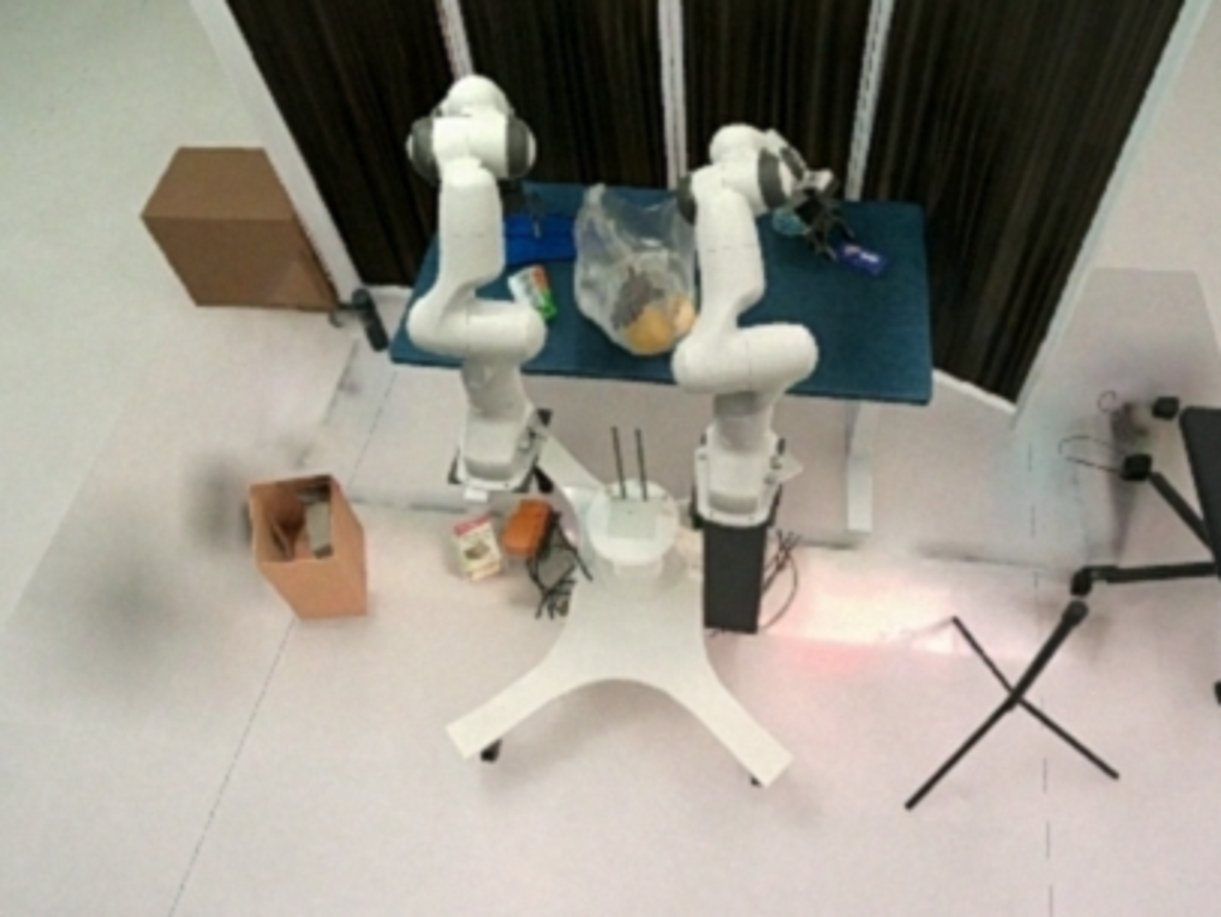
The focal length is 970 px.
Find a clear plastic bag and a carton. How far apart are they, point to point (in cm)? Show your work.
Clear plastic bag: pixel (608, 278), depth ~ 202.3 cm
Carton: pixel (209, 196), depth ~ 301.1 cm
Difference across the image ~ 134.2 cm
Depth difference = 301.1 - 202.3 = 98.8 cm
Distance = sqrt(difference across the image**2 + depth difference**2) = sqrt(134.2**2 + 98.8**2) = 166.6 cm
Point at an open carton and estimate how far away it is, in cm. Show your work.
Pixel: (272, 527)
Edge pixels: (302, 478), (316, 618)
Size in the image = sqrt((316 - 302)**2 + (618 - 478)**2) = 141 px
Real size ~ 38.0 cm
Distance = focal length * real size / size in the image = 970 * 38.0 / 141 = 261.4 cm
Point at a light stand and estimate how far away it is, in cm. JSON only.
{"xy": [1057, 641], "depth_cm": 187.6}
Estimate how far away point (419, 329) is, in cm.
175.7
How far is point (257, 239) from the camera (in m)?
3.012
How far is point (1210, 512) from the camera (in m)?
2.153
